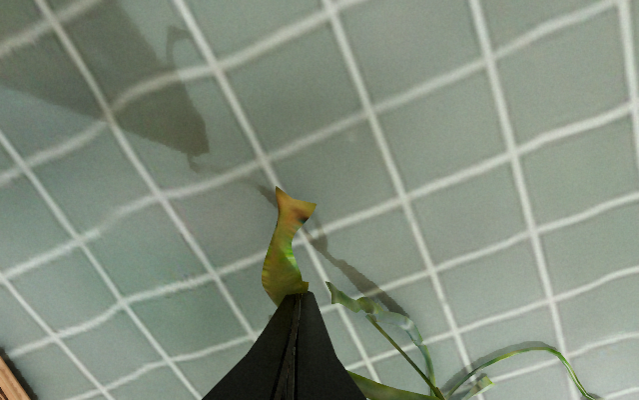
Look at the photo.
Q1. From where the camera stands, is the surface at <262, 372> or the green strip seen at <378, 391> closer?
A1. The surface at <262, 372>

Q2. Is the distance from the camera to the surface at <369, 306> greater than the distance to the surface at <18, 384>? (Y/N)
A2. N

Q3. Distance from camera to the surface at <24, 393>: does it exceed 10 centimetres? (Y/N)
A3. Y

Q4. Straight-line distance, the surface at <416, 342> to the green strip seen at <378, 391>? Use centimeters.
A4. ~7.0 centimetres

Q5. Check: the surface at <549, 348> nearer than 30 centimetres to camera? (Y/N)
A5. Y

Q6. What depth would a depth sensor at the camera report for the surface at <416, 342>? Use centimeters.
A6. ~15.9 centimetres

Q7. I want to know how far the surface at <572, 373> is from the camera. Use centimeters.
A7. ~16.5 centimetres

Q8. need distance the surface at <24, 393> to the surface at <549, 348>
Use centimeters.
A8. ~28.0 centimetres

